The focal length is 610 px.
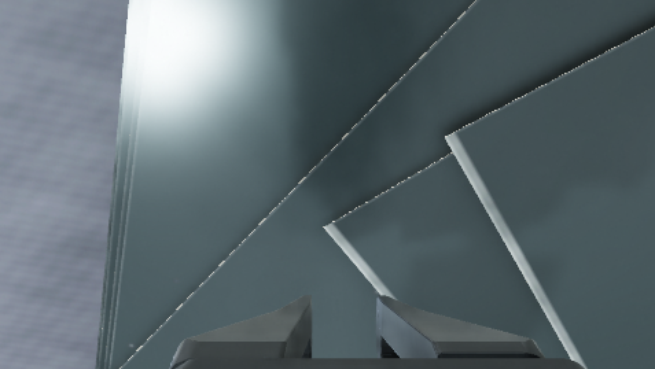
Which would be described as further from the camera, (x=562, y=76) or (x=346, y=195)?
(x=346, y=195)

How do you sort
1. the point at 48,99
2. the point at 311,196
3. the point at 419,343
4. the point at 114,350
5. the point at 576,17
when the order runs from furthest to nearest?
the point at 48,99, the point at 114,350, the point at 311,196, the point at 576,17, the point at 419,343

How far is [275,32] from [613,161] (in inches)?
4.47

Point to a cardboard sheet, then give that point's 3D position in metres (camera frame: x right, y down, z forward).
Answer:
[138, 13], at (-0.054, -0.049, 0.174)

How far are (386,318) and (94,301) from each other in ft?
0.830

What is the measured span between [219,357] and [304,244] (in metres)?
0.112

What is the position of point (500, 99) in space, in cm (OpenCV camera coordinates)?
(5.3, -2.6, 18.6)

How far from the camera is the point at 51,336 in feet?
1.211

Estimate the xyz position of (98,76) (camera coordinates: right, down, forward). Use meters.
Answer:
(-0.108, -0.051, 0.286)

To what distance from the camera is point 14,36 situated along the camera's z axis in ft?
0.903

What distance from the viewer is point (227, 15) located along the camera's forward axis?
172 mm

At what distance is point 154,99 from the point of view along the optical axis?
0.185 metres

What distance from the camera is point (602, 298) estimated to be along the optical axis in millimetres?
224

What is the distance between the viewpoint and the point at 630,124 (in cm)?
18.8

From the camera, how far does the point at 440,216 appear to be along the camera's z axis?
0.674 feet

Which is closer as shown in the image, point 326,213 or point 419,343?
point 419,343

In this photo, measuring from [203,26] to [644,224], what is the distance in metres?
0.158

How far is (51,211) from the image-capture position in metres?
0.324
